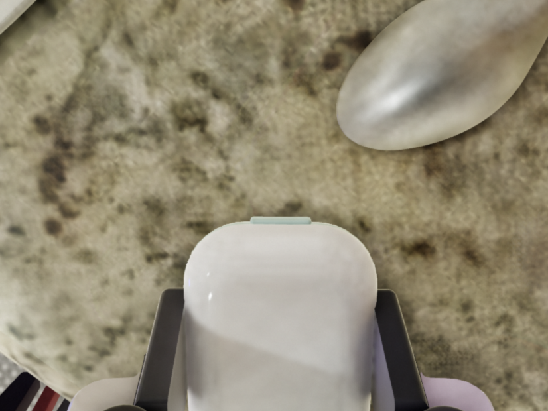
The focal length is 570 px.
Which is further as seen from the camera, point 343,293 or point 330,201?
point 330,201

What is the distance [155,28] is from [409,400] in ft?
0.349

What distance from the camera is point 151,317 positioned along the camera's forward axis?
16.5cm

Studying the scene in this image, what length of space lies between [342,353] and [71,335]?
8.7 cm

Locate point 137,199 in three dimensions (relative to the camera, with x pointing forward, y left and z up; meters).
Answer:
(0.156, 0.038, 0.002)

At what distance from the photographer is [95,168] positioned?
0.506ft

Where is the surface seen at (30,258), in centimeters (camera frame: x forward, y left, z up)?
(16.1, 7.0, -1.5)

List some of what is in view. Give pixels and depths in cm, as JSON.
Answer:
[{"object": "metal spoon", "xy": [446, 46], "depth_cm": 13.3}]

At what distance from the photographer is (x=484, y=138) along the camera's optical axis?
0.493 ft

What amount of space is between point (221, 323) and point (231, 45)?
71 millimetres

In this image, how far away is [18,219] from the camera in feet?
0.519

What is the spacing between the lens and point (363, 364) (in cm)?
12.8

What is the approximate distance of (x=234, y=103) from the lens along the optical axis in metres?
0.149

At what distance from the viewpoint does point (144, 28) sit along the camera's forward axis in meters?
0.145

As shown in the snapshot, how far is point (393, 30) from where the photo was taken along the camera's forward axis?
13.8cm

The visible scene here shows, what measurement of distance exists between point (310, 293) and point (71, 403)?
52 mm

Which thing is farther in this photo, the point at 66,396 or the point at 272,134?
the point at 66,396

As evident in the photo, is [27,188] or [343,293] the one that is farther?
[27,188]
